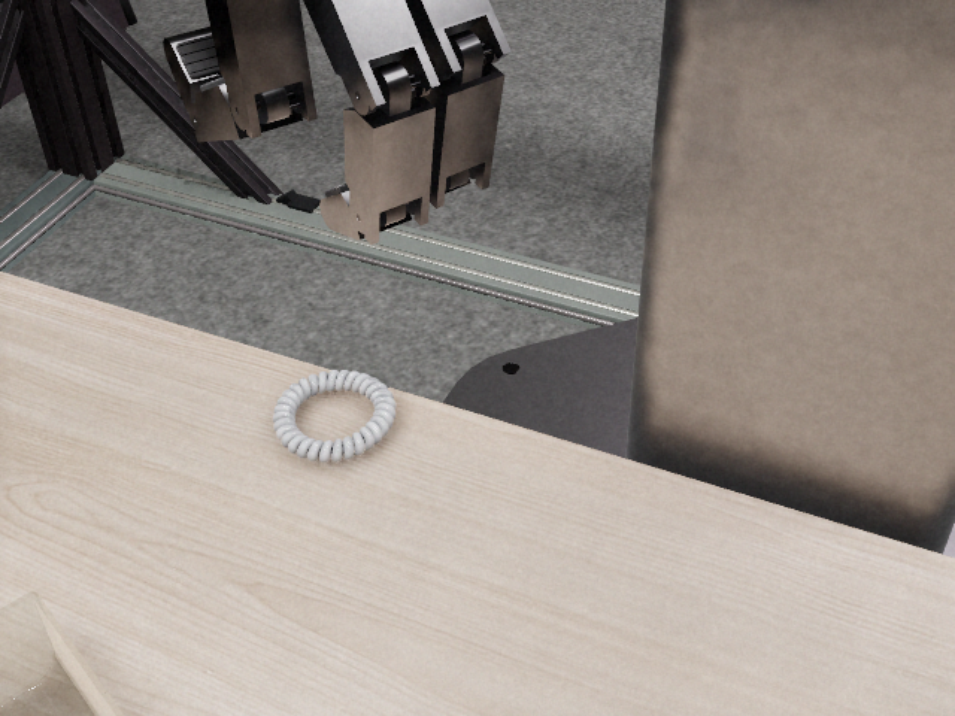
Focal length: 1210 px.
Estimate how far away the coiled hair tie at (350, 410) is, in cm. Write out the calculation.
Real span ≈ 5.2 cm
Edges: (276, 432), (393, 398)
Apparent span = √((393 - 276)² + (432 - 398)²) = 122 px
Depth = focal length × real span / apparent span = 1210 × 5.2 / 122 = 51.6 cm
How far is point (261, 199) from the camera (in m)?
1.705
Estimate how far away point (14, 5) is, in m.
1.580
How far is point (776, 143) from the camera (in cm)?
40.5
